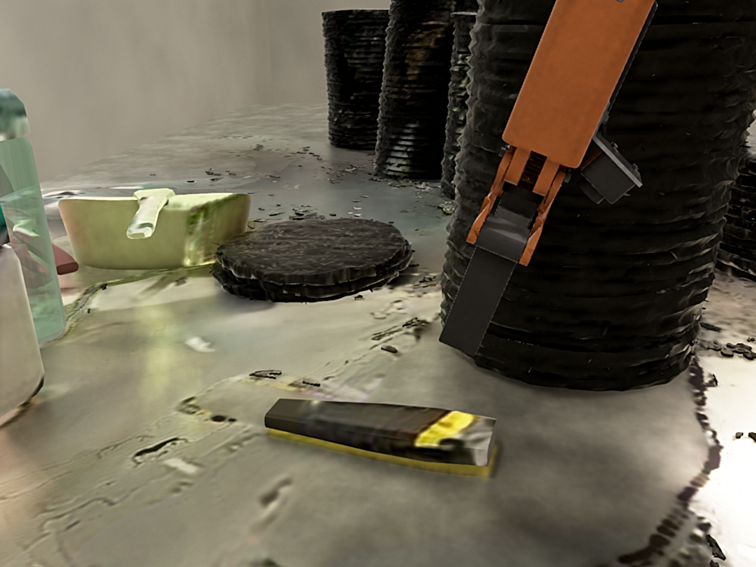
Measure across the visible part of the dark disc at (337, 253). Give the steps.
True size ≈ 19.9 cm
Edge pixels: (215, 253), (404, 253)
Size in pixels = 404 - 215 = 189 px
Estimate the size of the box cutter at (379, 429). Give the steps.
True size ≈ 15.3 cm
Edge pixels: (264, 420), (495, 440)
Size in pixels = sqrt((495 - 264)^2 + (440 - 420)^2) = 232 px
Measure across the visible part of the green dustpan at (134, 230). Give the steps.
True size ≈ 19.9 cm
Edge pixels: (67, 235), (247, 223)
Size in pixels = sqrt((247 - 67)^2 + (235 - 223)^2) = 180 px
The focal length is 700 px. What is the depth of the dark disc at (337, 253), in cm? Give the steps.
Depth = focal length * true size / size in pixels = 700 * 19.9 / 189 = 73.7 cm
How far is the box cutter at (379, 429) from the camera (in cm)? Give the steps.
Depth = focal length * true size / size in pixels = 700 * 15.3 / 232 = 46.2 cm
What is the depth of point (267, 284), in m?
0.687
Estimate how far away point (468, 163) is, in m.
0.533
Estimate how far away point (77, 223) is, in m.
0.761
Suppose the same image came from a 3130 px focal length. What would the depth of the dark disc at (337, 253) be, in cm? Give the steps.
Depth = focal length * true size / size in pixels = 3130 * 19.9 / 189 = 329.6 cm
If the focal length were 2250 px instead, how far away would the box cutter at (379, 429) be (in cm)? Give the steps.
Depth = focal length * true size / size in pixels = 2250 * 15.3 / 232 = 148.4 cm
